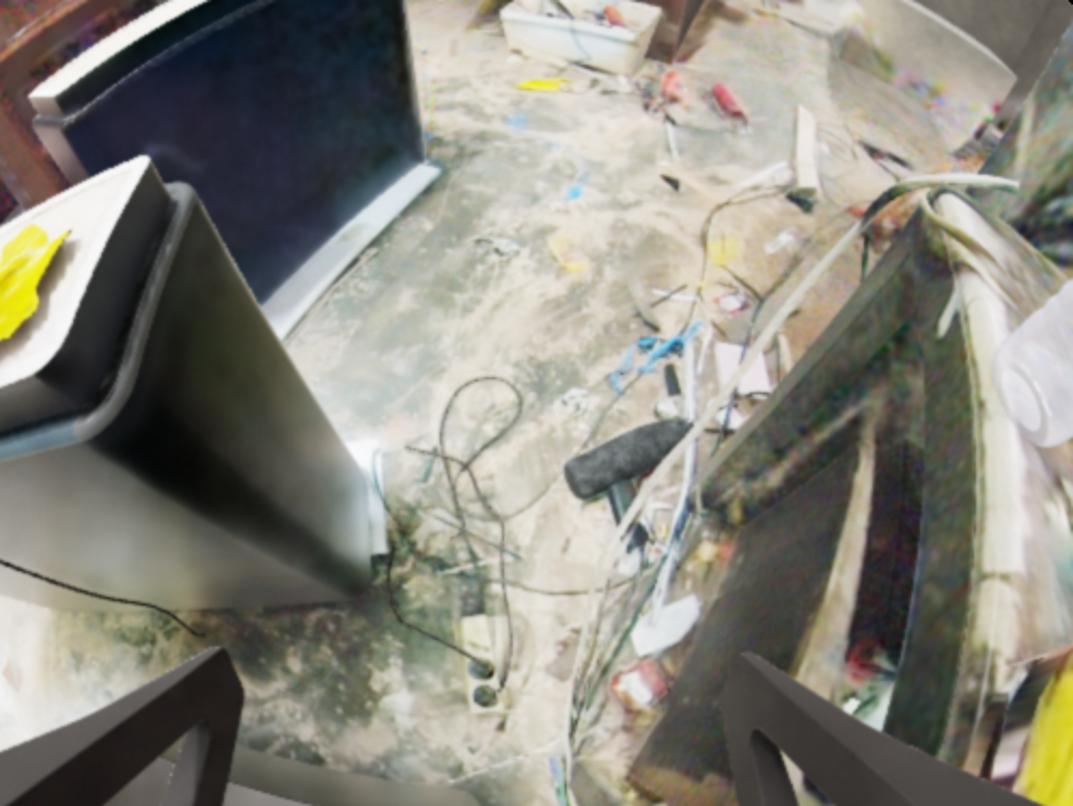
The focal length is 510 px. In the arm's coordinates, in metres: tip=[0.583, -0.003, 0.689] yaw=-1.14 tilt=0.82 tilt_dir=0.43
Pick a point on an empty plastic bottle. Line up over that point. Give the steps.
Empty plastic bottle: pixel (1039, 369)
Spot straight below the gripper: (499, 669)
Gap right in the picture: about 0.240 m
Gap up in the picture: about 0.096 m
Picture right, in the arm's axes = (cos(yaw), sin(yaw)) = (cos(-1.14), sin(-1.14)) = (0.418, -0.909)
Picture up, in the arm's axes = (-sin(yaw), cos(yaw)) = (0.909, 0.418)
Move = gap right * picture right + gap up * picture up = 0.240 * (0.418, -0.909) + 0.096 * (0.909, 0.418) = (0.188, -0.178) m
Target = tip + move = (0.583, -0.003) + (0.188, -0.178) = (0.771, -0.181) m
Length of the move = sqrt(0.188^2 + (-0.178)^2) = 0.259 m
Lined up to begin with (within 0.02 m)? 0.259 >= 0.02, so no
